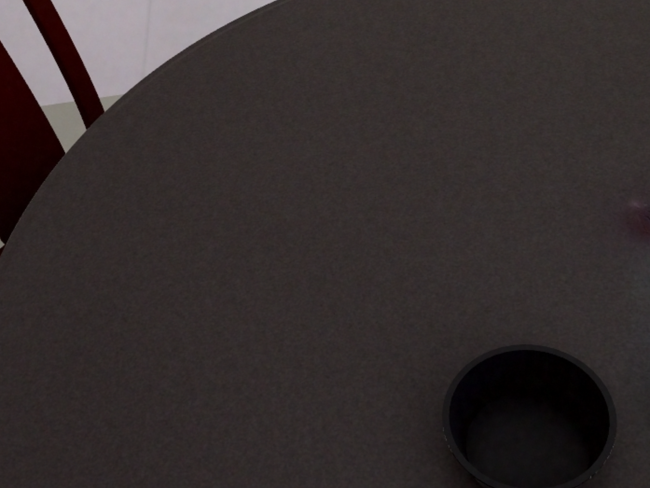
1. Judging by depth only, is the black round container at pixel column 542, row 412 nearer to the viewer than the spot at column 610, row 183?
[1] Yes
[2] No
1
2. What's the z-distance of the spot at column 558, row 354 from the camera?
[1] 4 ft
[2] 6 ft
1
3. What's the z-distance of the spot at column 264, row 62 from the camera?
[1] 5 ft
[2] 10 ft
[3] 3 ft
1
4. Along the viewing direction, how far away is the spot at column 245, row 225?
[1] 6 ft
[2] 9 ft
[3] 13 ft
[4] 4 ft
4
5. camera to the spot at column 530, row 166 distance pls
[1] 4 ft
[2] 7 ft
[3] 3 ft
1
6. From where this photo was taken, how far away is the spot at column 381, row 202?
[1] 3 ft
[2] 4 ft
2
